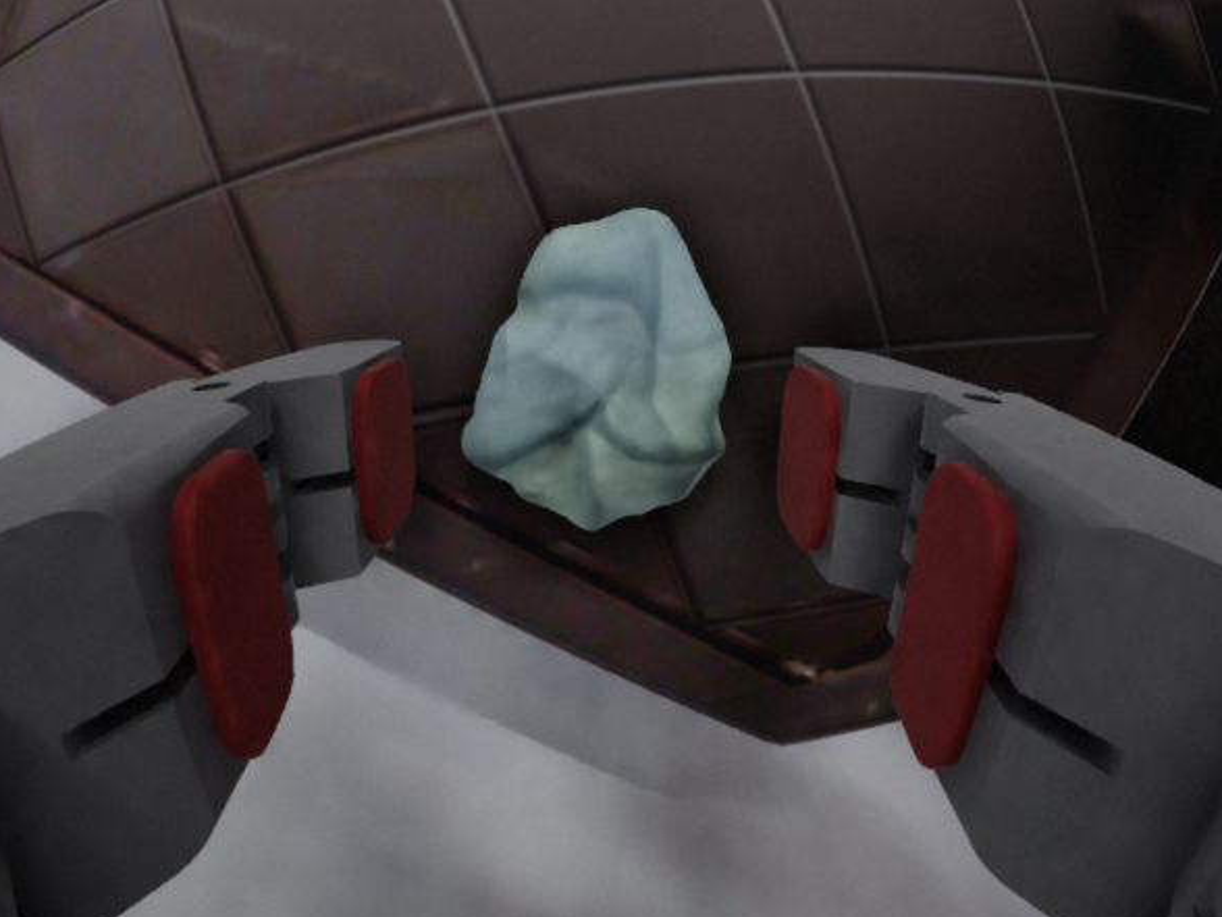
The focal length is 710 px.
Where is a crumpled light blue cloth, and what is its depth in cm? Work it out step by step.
Position in the image: (564, 394)
Endpoints: (554, 511), (681, 239)
Span in pixels = √((681 - 554)² + (511 - 239)²) = 300 px
Actual span ≈ 6.1 cm
Distance from the camera = focal length · actual span / span in pixels = 710 · 6.1 / 300 = 14.4 cm
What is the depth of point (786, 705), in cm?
18.9
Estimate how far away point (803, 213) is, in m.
0.143
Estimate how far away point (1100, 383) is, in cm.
15.6
